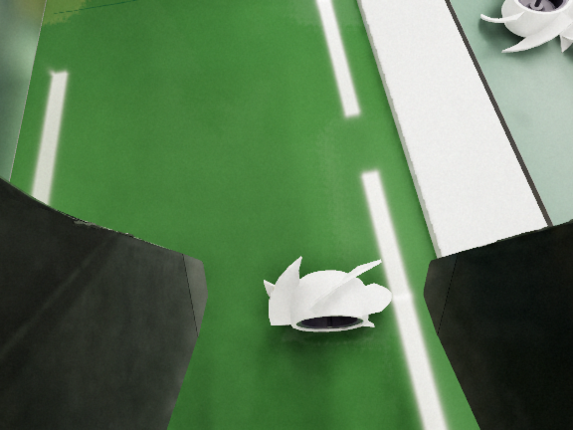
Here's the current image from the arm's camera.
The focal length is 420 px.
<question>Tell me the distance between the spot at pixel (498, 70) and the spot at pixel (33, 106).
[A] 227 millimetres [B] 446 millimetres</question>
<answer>A</answer>
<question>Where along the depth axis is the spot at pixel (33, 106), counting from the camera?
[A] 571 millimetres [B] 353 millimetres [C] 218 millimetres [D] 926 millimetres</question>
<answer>C</answer>
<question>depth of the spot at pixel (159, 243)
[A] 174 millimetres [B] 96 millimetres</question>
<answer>A</answer>
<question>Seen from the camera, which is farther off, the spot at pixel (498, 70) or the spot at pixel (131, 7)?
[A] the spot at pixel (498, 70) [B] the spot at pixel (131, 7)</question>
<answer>B</answer>
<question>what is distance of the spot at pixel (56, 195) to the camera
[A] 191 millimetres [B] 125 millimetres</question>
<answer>A</answer>
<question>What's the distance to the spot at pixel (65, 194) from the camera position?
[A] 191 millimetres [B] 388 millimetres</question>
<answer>A</answer>
